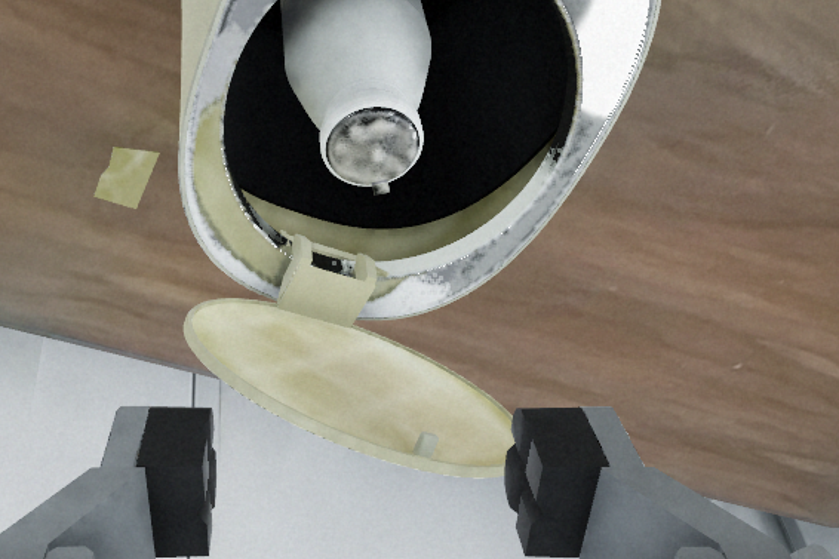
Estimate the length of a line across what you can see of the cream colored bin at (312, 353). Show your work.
True size ≈ 12.4 cm
Edge pixels: (178, 158), (591, 161)
Apparent size = √((591 − 178)² + (161 − 158)²) = 413 px
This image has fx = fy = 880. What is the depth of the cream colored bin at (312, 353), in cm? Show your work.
Distance from the camera = focal length × true size / apparent size = 880 × 12.4 / 413 = 26.4 cm
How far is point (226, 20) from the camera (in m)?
0.224
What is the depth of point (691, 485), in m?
0.720
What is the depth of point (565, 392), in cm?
61.0
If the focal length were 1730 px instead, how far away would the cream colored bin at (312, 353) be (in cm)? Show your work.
Distance from the camera = focal length × true size / apparent size = 1730 × 12.4 / 413 = 51.9 cm
